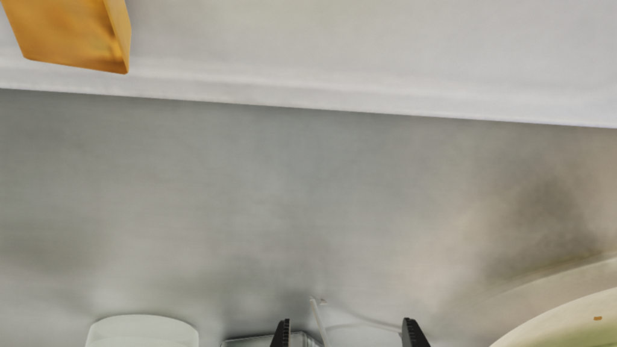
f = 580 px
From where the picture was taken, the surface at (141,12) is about 5 in away.
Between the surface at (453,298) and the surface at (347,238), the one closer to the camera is the surface at (347,238).
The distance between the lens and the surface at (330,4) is 5 in.
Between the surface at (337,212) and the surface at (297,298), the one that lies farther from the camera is the surface at (297,298).
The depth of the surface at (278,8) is 5 in.
